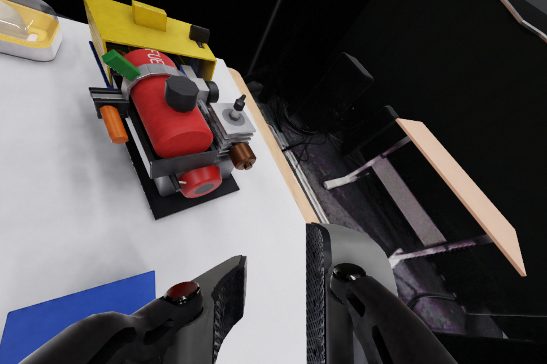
Query: What's the approach-axis offset to the guard @ (142, 18) from the fingertips?
Result: The approach depth from the fingertips to the guard @ (142, 18) is about 132 millimeters.
Query: how far is the hand from the tank @ (179, 113) at the finger tips
Result: The Euclidean distance from the gripper fingertips to the tank @ (179, 113) is 188 millimeters.
Query: tool tip to the orange cylinder @ (113, 121), in tool frame
Result: Expressed in the hand's own frame, the displacement to the orange cylinder @ (113, 121) is 182 millimeters to the left, 109 millimeters up and 93 millimeters forward.
Query: I'd like the distance from the camera to the spot at pixel (8, 267).
Result: The depth of the spot at pixel (8, 267) is 183 millimeters.
Query: what move, relative to the hand itself, reaches the spot at pixel (183, 42)
Result: Getting the fingertips onto the spot at pixel (183, 42) requires moving 152 millimeters to the left, 252 millimeters up and 167 millimeters forward.
